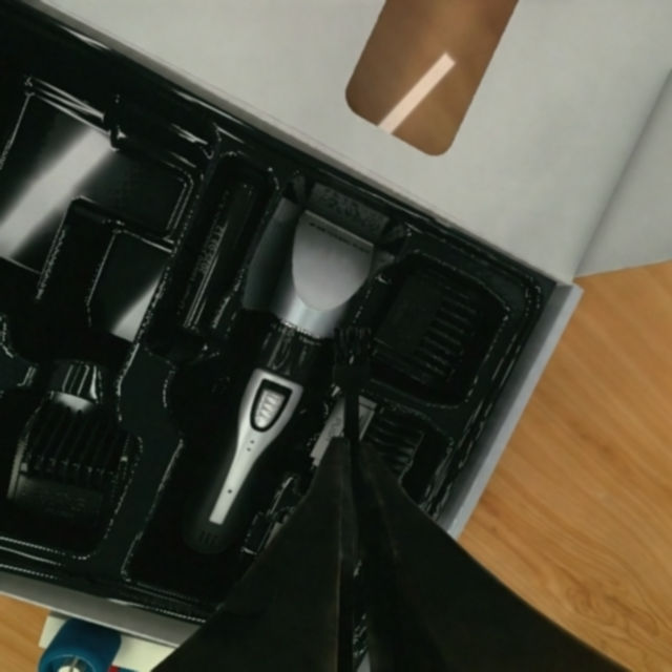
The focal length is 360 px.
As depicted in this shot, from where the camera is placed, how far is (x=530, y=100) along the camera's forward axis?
0.144m

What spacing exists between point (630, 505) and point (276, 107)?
1.027 ft

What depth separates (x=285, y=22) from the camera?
130 mm

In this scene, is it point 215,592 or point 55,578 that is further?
point 215,592

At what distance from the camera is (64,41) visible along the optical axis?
0.125 metres

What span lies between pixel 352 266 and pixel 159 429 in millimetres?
109

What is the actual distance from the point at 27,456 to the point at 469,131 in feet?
0.754

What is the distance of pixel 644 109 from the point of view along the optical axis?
15.0 cm

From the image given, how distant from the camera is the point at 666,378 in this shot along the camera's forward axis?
0.760 ft

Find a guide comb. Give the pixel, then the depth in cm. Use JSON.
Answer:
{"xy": [51, 505], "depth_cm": 16.2}

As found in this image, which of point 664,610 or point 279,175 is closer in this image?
point 279,175

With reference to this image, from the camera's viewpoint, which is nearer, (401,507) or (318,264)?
(401,507)

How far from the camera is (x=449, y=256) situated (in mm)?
150

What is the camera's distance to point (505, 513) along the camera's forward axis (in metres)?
0.233

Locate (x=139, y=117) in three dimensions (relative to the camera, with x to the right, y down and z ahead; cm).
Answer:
(-7.9, -8.8, 14.6)

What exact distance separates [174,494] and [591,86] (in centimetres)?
25.4

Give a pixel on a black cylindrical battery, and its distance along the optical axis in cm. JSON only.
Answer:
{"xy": [232, 223], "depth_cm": 14.8}

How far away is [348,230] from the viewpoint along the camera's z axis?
0.173 meters

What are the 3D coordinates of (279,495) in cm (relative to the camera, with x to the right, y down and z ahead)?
(-2.5, 7.0, 15.9)
